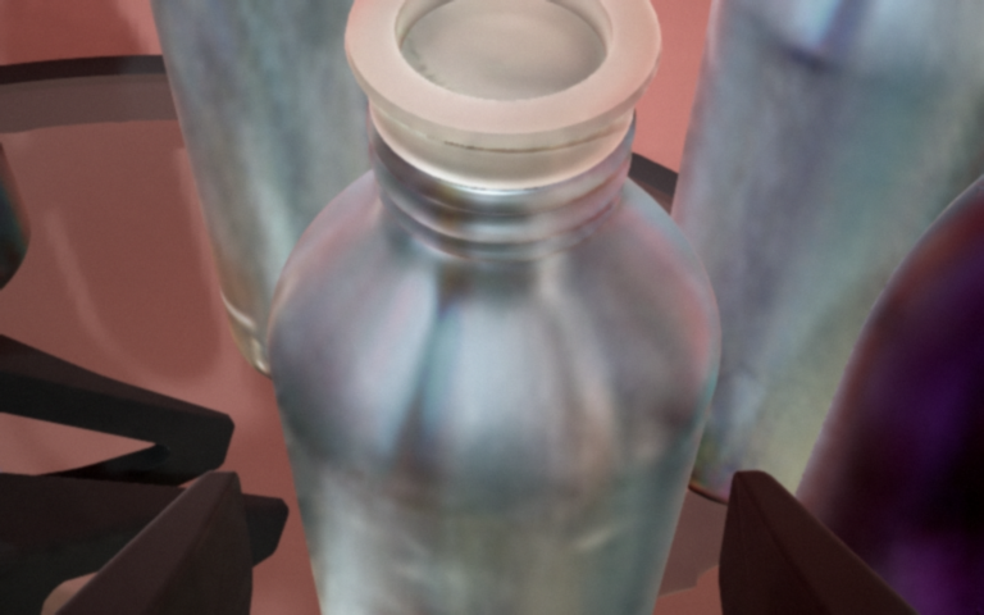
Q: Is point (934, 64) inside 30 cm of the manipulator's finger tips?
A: yes
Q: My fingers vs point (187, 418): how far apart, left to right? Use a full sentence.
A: With respect to the gripper tips, the lateral displacement of point (187, 418) is 6.6 cm left.
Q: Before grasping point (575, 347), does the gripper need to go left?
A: no
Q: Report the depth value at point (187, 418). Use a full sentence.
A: Point (187, 418) sits 26.1 cm from the camera.
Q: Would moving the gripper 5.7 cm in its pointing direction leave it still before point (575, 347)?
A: no
